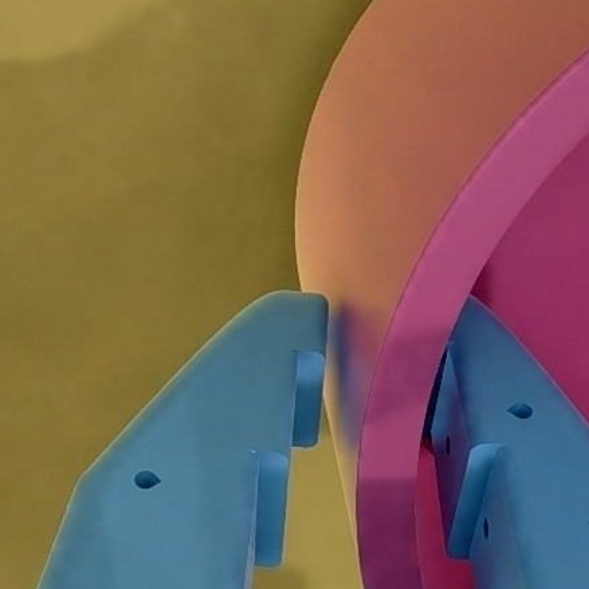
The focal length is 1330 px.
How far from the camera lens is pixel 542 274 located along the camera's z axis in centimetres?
14.4

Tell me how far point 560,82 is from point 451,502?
3.3 cm

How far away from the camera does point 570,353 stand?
14.8cm

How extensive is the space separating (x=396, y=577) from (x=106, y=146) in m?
0.08

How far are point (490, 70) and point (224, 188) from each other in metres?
0.08

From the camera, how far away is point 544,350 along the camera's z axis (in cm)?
14.8

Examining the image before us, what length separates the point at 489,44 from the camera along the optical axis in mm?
96

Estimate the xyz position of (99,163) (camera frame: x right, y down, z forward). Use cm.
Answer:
(-2.4, -1.6, 16.3)

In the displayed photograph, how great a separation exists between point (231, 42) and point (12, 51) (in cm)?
2.6

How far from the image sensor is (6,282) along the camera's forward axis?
16.8 centimetres

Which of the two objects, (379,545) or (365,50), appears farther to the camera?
(365,50)

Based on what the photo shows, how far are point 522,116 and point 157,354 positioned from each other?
3.87 inches

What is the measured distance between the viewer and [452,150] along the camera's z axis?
89mm

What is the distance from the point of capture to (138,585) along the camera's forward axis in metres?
0.08

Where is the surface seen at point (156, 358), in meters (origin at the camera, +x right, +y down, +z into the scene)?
(-0.018, 0.008, 0.174)

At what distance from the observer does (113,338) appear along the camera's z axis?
17.2cm

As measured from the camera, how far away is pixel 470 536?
0.10 metres

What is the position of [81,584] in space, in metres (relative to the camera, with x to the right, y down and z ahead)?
(-0.013, 0.017, 0.082)

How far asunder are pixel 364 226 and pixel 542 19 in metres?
0.02
